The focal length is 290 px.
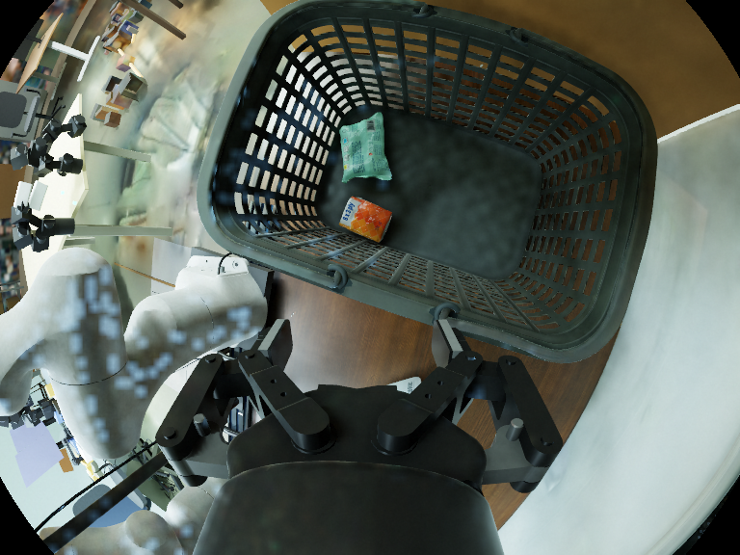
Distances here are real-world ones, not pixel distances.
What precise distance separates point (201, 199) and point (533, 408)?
311 mm

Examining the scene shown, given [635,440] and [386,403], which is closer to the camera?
[386,403]

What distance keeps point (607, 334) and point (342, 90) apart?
1.525 feet

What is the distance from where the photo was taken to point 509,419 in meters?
0.09

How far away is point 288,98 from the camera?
0.30 m

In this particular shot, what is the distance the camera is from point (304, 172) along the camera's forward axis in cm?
51.6

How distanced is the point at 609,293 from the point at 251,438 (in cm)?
29.1

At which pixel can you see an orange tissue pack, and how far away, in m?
[353, 218], 0.457 m

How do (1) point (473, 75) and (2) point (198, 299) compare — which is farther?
(1) point (473, 75)

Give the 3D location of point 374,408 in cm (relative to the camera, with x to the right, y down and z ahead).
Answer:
(0.2, 4.6, 9.5)

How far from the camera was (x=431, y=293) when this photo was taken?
0.26 metres

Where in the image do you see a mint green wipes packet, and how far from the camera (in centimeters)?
[358, 160], 43.6 centimeters

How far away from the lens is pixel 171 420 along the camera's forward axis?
0.252 ft

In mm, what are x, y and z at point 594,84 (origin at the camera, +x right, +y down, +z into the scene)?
(230, -198, 185)

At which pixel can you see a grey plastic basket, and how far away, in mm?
(484, 179), 435 mm

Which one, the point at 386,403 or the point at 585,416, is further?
the point at 585,416

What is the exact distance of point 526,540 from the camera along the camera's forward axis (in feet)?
1.36

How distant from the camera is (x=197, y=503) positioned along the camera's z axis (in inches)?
16.76

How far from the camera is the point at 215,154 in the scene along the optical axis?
0.24 metres

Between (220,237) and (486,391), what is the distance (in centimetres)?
25.6
